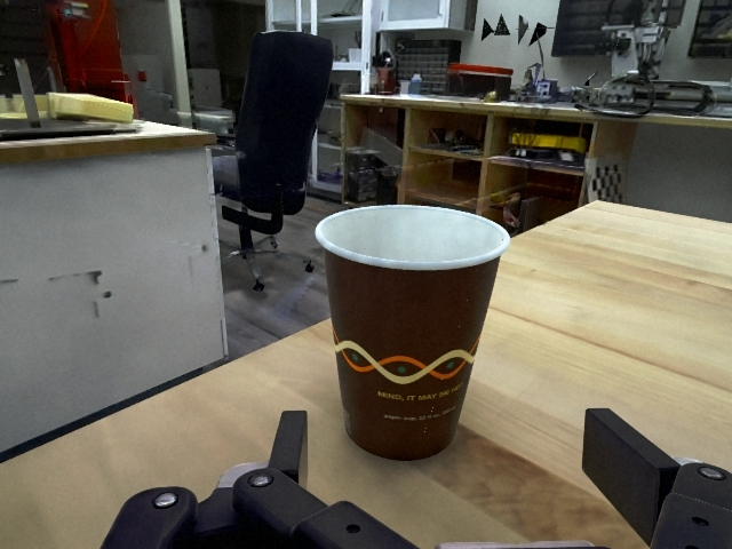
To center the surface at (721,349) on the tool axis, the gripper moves 234 mm to the right and 31 mm down.
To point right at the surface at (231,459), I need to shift 86 mm to the left and 50 mm down.
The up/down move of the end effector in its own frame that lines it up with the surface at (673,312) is 17 mm down.
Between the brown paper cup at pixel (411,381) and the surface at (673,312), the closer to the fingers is the brown paper cup at pixel (411,381).
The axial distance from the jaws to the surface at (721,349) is 170 mm.
